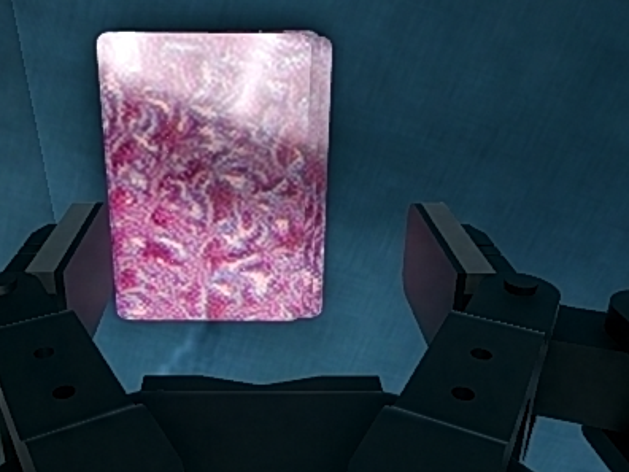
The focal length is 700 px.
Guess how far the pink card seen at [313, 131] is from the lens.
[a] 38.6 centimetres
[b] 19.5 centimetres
b
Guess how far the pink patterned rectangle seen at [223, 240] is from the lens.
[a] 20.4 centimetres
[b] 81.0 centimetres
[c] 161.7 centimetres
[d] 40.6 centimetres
a
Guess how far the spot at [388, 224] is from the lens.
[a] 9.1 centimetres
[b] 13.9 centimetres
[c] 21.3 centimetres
c
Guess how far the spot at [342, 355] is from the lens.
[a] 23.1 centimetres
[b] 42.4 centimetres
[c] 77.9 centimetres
a
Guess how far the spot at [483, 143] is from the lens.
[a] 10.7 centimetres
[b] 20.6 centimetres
b
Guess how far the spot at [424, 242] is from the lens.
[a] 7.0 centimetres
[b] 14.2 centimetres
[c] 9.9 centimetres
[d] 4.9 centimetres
b
